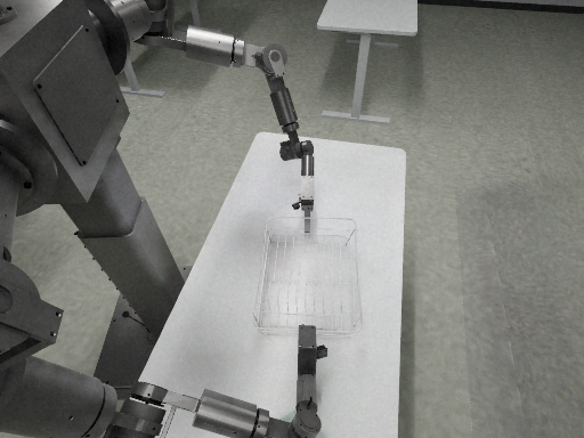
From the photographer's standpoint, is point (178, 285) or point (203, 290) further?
point (178, 285)

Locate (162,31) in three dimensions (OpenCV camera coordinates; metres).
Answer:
(-0.392, -0.568, 1.085)

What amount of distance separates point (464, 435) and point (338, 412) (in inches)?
38.49

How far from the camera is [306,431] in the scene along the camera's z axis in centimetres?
70.4

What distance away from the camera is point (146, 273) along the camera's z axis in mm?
1071

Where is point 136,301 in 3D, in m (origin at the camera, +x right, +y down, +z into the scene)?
(-0.521, 0.277, 1.200)

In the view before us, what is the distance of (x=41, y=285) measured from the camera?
2.07 metres

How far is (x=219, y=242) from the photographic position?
4.253 ft

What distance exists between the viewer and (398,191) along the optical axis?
1.45 m

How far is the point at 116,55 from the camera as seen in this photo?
2.864 feet

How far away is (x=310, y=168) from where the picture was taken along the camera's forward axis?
1.27 metres

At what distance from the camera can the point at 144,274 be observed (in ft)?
3.53

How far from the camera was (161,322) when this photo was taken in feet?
4.33

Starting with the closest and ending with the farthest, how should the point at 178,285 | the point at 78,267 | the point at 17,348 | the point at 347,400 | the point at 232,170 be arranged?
the point at 17,348 → the point at 347,400 → the point at 178,285 → the point at 78,267 → the point at 232,170

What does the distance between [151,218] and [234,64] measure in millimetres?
550

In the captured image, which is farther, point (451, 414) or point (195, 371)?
point (451, 414)

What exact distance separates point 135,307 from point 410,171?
6.907 feet

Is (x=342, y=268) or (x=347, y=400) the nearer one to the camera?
(x=347, y=400)

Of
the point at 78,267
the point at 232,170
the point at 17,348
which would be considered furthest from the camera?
the point at 232,170

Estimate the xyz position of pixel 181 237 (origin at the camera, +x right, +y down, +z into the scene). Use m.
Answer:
(-0.701, 0.120, 2.283)

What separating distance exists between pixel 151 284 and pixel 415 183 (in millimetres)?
2018

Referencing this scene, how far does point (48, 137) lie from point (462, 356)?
1.89 m

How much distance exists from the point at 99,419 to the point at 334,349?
0.63m
